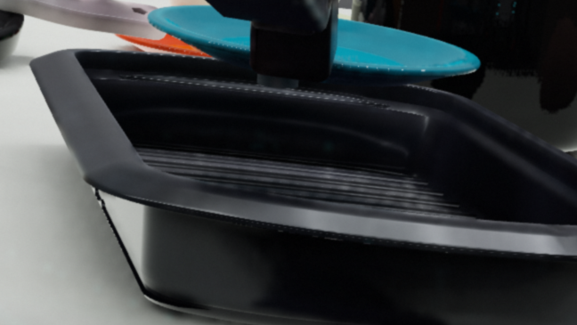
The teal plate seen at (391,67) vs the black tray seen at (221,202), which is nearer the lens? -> Going with the black tray.
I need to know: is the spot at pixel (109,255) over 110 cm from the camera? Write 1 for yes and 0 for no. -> 0
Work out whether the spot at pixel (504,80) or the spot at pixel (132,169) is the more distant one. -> It would be the spot at pixel (504,80).
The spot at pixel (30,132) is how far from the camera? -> I'd estimate 64.0 cm.
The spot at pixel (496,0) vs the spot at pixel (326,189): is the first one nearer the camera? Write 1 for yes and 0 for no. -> 0
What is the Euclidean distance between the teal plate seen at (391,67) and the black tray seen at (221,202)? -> Around 13.0 cm.
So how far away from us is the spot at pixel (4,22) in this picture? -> It's 78.2 cm away.
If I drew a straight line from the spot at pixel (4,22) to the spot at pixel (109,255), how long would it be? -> Estimated: 32.1 cm.
